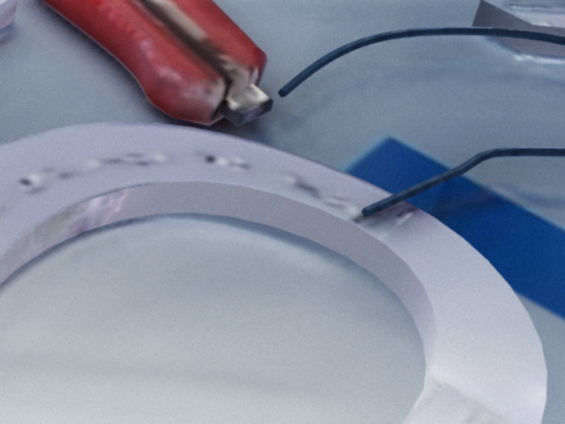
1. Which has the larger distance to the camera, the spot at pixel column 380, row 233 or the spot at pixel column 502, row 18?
spot at pixel column 502, row 18
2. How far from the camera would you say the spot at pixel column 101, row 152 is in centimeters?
46.8
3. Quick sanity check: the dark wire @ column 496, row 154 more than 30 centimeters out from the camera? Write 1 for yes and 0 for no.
1
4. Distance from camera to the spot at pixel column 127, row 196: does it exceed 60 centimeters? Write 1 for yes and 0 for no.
0
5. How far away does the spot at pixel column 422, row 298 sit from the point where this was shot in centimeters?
45.6
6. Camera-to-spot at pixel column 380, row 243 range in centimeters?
46.5
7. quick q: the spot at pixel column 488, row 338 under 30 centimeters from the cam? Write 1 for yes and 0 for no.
0
